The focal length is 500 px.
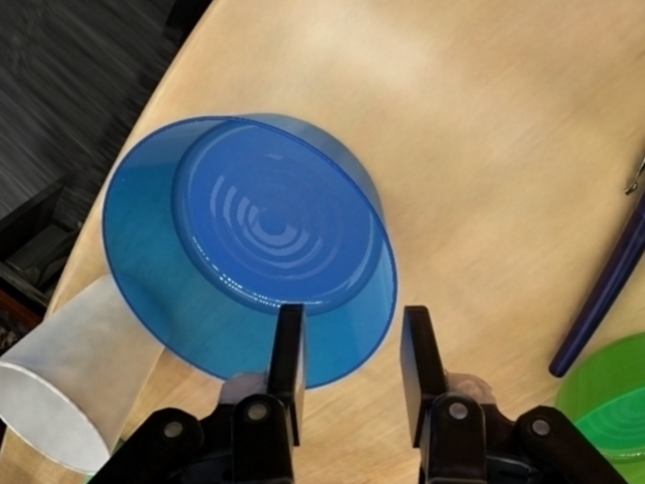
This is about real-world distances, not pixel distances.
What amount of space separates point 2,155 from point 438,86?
6.264 ft

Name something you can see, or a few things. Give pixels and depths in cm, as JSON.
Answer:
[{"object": "blue bowl", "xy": [216, 279], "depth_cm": 24.3}, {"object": "dark purple pen", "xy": [597, 303], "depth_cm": 18.8}, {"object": "white cup", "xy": [105, 374], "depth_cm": 21.0}]

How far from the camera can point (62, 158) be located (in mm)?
1531

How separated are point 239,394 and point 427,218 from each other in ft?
0.39

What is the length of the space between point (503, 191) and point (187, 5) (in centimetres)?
111.3

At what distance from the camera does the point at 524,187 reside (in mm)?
186

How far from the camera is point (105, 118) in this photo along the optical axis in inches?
53.45

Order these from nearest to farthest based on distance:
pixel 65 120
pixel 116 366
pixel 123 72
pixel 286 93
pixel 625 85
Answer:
pixel 625 85, pixel 286 93, pixel 116 366, pixel 123 72, pixel 65 120

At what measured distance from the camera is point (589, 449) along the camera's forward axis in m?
0.09

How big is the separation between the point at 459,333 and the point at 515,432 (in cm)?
13.1

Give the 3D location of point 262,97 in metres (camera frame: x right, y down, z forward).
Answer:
(-0.024, -0.058, 0.196)

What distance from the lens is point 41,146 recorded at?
60.22 inches

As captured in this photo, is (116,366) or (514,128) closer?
(514,128)

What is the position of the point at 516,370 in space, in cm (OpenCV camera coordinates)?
(9.6, 6.3, 22.9)

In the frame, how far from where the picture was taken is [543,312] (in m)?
0.21

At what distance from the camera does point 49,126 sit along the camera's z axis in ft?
4.85

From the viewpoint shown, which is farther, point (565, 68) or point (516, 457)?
point (565, 68)

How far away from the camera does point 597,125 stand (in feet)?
0.54
